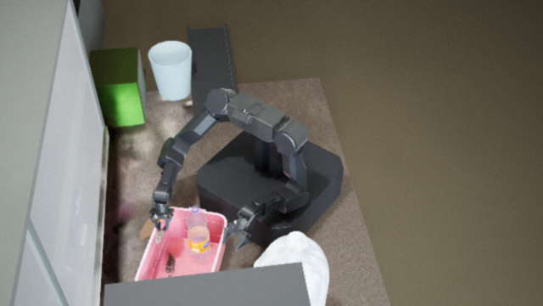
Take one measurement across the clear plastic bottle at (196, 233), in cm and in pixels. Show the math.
Actual span ≈ 10.6 cm
Endpoints: (187, 234), (209, 232)
Apparent span = sqrt((209 - 187)^2 + (234 - 232)^2) = 22 px
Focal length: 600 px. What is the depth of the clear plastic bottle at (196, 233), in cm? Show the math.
Depth = focal length * actual span / apparent span = 600 * 10.6 / 22 = 289.1 cm
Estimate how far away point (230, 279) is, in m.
2.096
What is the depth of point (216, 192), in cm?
304.8
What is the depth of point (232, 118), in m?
2.810
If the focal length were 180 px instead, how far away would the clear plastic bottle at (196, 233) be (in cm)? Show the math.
Depth = focal length * actual span / apparent span = 180 * 10.6 / 22 = 86.7 cm
